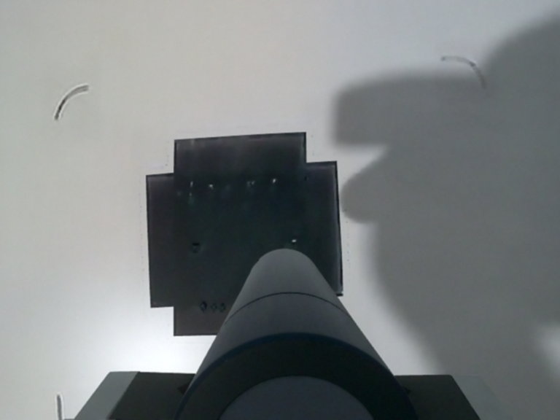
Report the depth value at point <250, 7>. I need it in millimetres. I'd estimate 392 millimeters.
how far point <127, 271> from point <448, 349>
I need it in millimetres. 248 millimeters
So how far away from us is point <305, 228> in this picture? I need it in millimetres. Looks like 382 millimeters.
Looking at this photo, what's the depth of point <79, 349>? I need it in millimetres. 385 millimeters, roughly.
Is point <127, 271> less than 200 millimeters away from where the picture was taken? No
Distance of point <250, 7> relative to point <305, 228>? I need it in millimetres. That's roughly 177 millimeters.
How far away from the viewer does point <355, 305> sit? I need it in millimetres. Looks like 378 millimeters.
